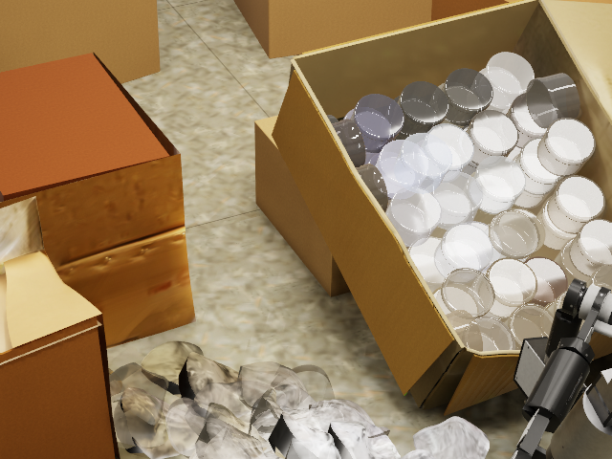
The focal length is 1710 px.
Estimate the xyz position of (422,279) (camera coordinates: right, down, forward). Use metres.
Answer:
(0.192, 0.083, 2.826)

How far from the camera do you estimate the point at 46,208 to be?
2.94 meters

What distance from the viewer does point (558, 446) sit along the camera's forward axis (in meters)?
2.29

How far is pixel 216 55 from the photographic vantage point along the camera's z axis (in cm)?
407.4

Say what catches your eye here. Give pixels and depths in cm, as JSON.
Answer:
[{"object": "bagged container", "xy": [465, 446], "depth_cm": 273.5}]

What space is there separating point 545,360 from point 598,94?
622 mm

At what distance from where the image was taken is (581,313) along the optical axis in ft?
8.57

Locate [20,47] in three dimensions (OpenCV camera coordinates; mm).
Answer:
(-624, -398, 3748)

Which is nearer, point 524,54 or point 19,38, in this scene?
point 524,54

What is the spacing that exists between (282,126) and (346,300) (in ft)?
1.26

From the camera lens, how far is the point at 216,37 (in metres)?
4.15

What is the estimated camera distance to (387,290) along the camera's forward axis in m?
2.92

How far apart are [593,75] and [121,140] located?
2.833ft

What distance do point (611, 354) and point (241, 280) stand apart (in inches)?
28.45

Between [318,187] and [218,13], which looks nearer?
[318,187]

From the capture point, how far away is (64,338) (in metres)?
2.69

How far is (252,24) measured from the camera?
163.51 inches

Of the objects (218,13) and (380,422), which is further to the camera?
(218,13)
